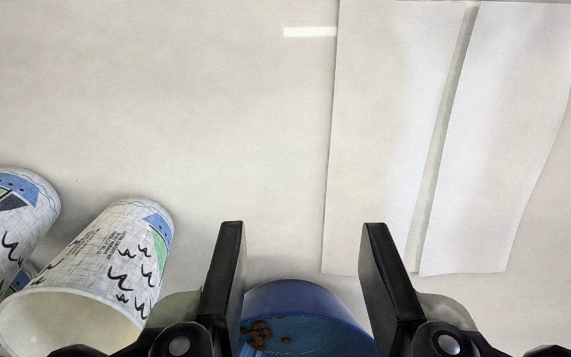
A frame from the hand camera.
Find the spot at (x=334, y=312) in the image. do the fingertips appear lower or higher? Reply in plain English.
In the image, the fingertips appear higher than the spot at (x=334, y=312).
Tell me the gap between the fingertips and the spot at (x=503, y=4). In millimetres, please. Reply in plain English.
From the end effector fingertips to the spot at (x=503, y=4) it is 214 mm.
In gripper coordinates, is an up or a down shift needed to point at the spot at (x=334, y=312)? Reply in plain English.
To aim directly at the spot at (x=334, y=312), the end effector must shift, in its own frame, down.
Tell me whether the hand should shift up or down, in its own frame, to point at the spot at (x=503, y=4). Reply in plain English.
To aim directly at the spot at (x=503, y=4), the end effector must shift, in its own frame, up.
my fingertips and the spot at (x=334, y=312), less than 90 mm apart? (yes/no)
No
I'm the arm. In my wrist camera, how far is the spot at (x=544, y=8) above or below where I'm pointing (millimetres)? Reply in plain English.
For the arm to point straight at the spot at (x=544, y=8), its up/down shift in the gripper's own frame is 57 mm up.
